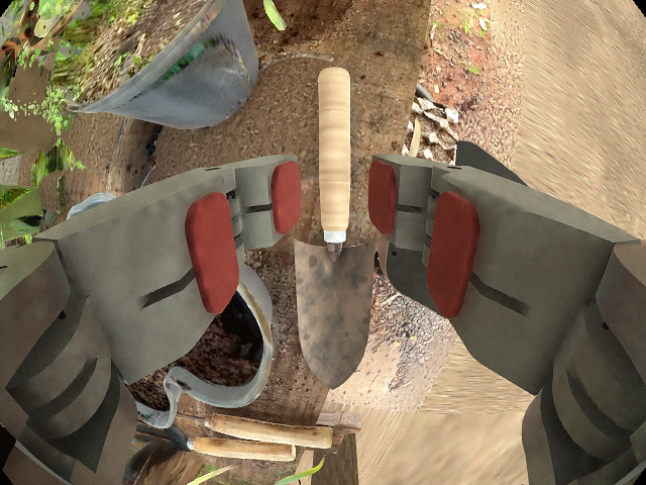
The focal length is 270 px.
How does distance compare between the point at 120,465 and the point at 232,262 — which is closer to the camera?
the point at 120,465

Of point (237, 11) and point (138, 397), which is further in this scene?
point (138, 397)

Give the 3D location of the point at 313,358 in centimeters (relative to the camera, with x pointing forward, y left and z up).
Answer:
(21.8, 0.8, -9.9)

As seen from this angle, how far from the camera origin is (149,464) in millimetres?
203

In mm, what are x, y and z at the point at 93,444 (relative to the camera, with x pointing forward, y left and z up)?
(25, 39, -34)

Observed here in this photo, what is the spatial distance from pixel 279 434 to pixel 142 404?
0.457 ft

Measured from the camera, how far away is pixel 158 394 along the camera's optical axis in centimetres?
18.7

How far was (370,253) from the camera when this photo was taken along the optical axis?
0.645 ft

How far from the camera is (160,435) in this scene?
249mm

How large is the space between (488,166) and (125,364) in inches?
33.33

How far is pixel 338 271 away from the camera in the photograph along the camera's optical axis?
20.9cm

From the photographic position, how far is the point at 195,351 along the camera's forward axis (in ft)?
0.580

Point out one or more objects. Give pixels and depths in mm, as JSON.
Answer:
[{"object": "hand fork", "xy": [222, 444], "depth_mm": 231}, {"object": "grey round pot", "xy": [157, 66], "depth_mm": 85}, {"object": "metal trowel", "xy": [329, 331], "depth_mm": 216}]

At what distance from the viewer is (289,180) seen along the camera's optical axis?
4.63 inches

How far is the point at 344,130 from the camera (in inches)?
6.90

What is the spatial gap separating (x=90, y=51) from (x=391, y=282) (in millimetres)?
753

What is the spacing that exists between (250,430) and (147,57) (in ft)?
1.005

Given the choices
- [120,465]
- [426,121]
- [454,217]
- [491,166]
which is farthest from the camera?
[491,166]
